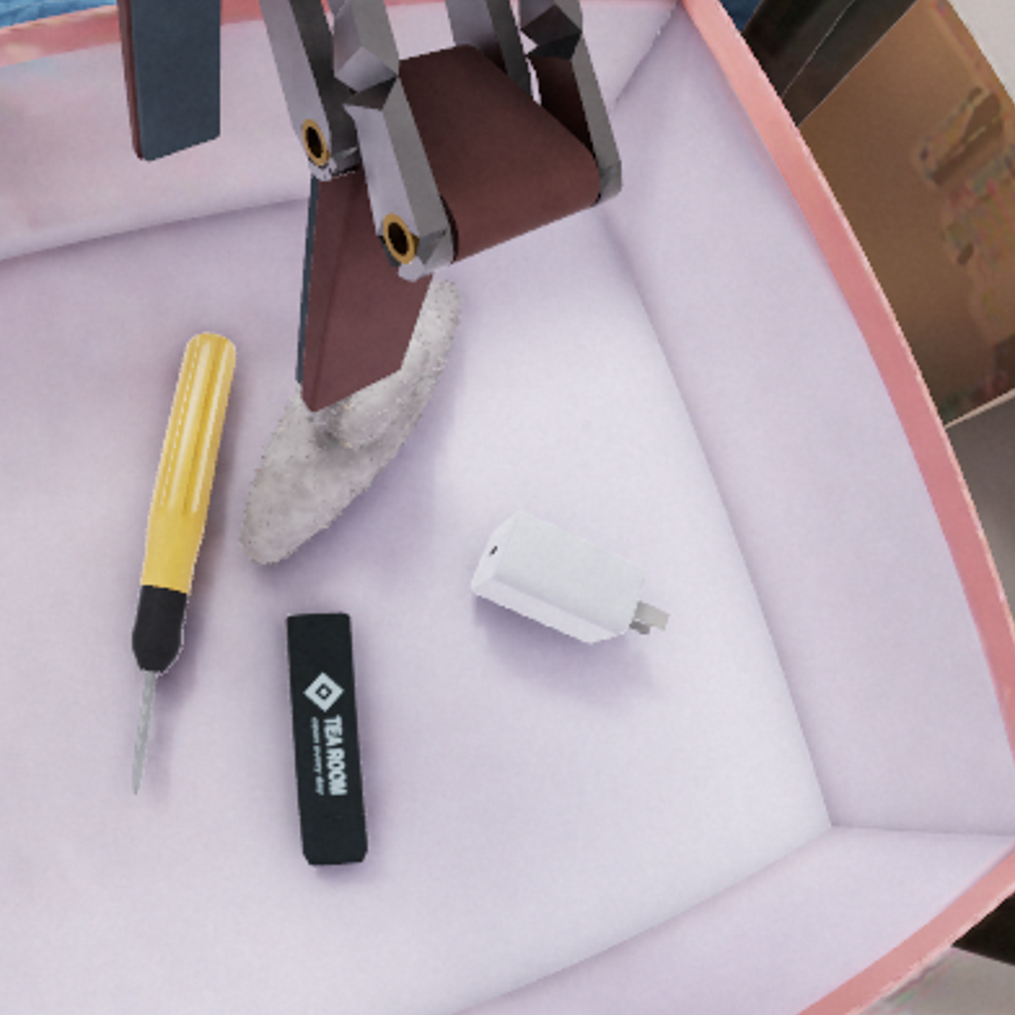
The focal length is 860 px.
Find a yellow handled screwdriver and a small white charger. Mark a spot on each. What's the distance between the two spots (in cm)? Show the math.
Yellow handled screwdriver: at (179, 511), depth ≈ 25.5 cm
Small white charger: at (519, 576), depth ≈ 25.3 cm
Offset in the image plane ≈ 10.6 cm
Depth offset = 25.5 − 25.3 = 0.2 cm
Straight-line distance = √(offset in the image plane² + depth offset²) = √(10.6² + 0.2²) = 10.6 cm
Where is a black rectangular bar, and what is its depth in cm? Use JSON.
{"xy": [312, 705], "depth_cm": 24.9}
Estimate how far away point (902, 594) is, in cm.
24.0
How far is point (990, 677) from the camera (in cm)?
20.8
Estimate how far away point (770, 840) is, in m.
0.282
